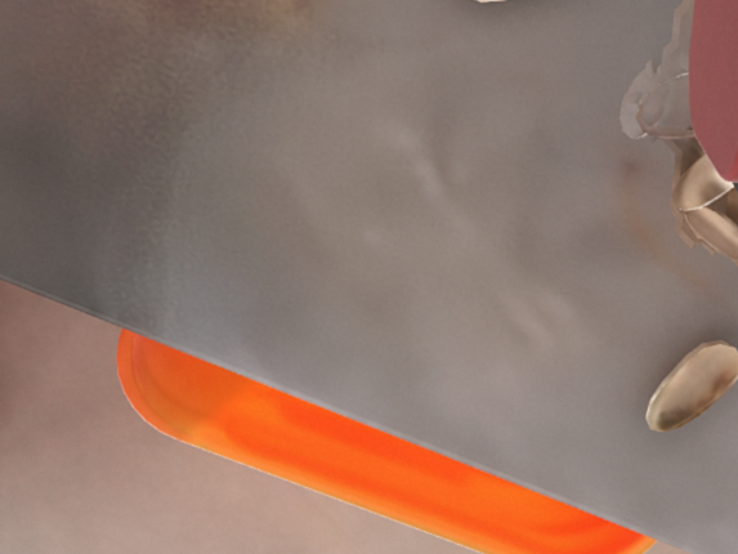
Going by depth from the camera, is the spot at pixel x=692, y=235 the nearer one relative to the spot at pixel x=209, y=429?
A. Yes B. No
A.
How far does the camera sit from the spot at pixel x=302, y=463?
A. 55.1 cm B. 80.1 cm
B.
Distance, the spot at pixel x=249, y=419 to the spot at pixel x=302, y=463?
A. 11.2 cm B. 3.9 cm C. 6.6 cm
B.
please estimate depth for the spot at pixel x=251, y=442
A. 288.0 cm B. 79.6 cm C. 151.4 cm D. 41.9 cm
B.
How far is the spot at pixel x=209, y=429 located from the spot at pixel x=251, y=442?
2.5 cm
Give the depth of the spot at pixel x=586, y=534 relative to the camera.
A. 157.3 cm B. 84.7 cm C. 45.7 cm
B.
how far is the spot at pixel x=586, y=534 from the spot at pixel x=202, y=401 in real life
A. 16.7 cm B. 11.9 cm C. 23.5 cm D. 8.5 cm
C.
